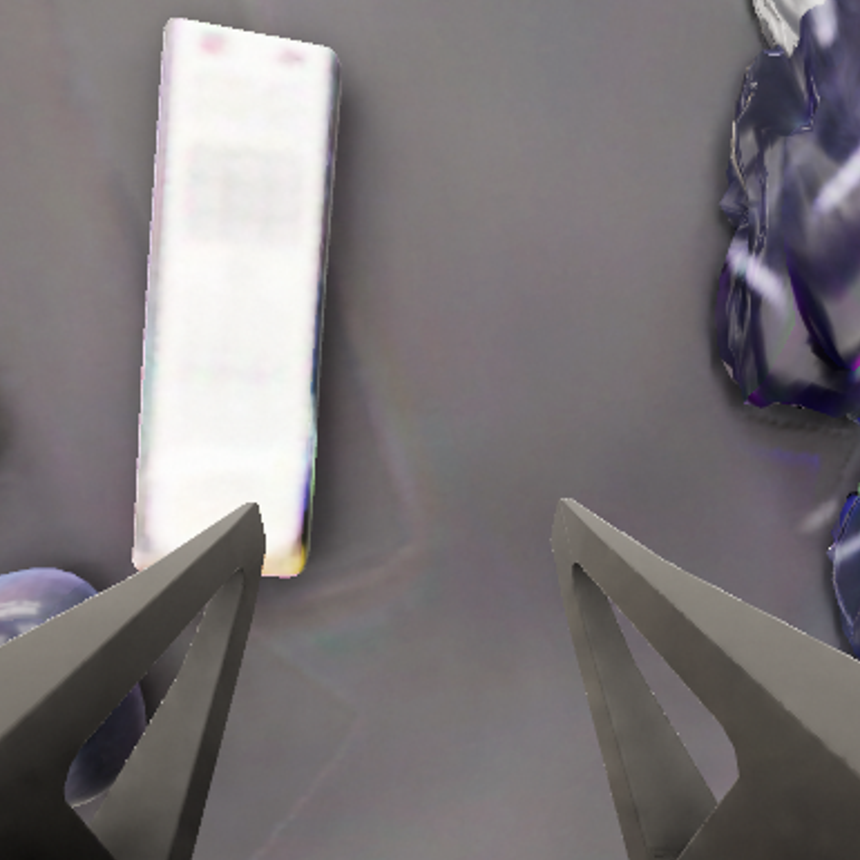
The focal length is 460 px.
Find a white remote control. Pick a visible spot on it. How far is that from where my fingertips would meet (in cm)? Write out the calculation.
Where the fingertips would meet: pixel (409, 523), depth ≈ 11.1 cm
White remote control: pixel (266, 233), depth ≈ 14.6 cm
Ahead = object depth − fingertip depth = 14.6 − 11.1 = 3.5 cm
Right of the fingertips ≈ -4.7 cm
Down from the fingertips ≈ -8.3 cm
Straight-line distance = √(ahead² + right² + down²) = √(3.5² + (-4.7)² + (-8.3)²) = 10.2 cm
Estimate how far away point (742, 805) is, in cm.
5.2
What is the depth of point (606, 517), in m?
0.188
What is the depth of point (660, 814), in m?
0.076
